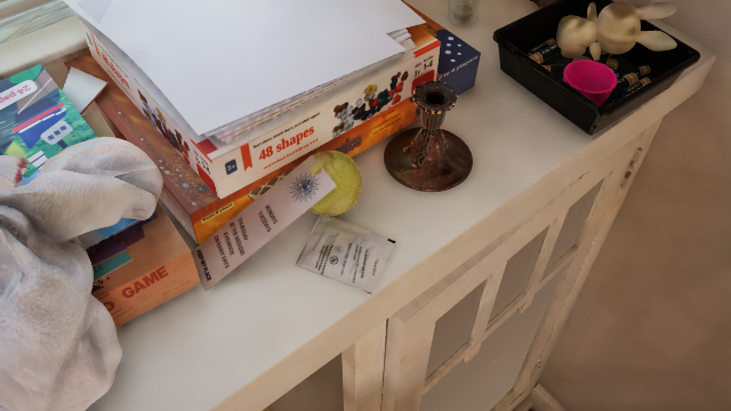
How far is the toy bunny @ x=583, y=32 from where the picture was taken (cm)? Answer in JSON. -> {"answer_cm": 76.5}
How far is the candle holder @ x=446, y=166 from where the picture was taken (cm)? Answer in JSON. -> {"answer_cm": 67.7}
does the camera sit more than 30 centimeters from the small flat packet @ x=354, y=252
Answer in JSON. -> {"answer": true}
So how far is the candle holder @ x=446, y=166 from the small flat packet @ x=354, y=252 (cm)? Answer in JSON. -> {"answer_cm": 14.2}
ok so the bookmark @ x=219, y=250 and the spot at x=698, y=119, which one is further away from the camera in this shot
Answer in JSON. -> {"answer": "spot at x=698, y=119"}
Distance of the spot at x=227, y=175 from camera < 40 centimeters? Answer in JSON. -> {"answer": false}
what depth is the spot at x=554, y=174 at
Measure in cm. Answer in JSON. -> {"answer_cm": 70.3}
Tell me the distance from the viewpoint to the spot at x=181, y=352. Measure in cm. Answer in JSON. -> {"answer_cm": 54.9}
